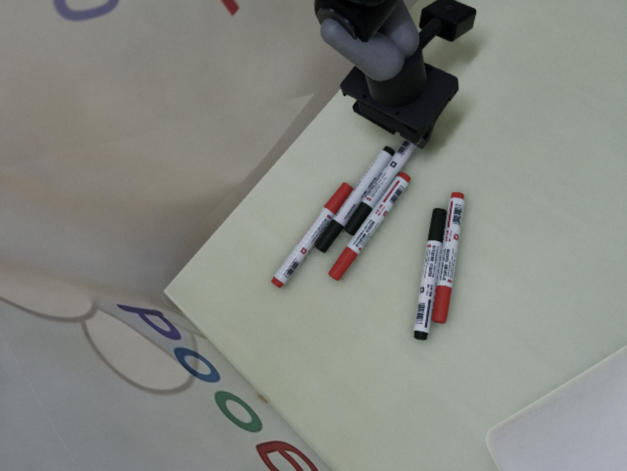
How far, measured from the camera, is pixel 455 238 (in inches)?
27.73

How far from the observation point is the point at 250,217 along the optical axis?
0.806 m

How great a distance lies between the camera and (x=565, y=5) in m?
0.761

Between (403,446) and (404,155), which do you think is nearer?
(403,446)

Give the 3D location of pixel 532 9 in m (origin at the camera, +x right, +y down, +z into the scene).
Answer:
(0.248, -0.256, 0.772)

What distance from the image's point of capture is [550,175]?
70.8cm

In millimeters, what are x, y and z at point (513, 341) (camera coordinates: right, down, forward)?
(196, 104, 668)

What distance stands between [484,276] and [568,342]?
0.103 m

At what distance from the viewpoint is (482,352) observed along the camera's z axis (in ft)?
2.214

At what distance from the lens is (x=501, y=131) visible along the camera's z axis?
739mm

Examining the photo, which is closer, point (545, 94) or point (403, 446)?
point (403, 446)

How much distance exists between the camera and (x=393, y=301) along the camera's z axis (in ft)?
2.361

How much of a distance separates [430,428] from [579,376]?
21.3 cm

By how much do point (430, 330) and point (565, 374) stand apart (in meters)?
0.134

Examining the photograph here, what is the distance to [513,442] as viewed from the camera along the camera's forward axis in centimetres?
45.9

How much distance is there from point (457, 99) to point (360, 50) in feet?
0.700

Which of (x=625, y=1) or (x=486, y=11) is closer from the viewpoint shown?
(x=625, y=1)
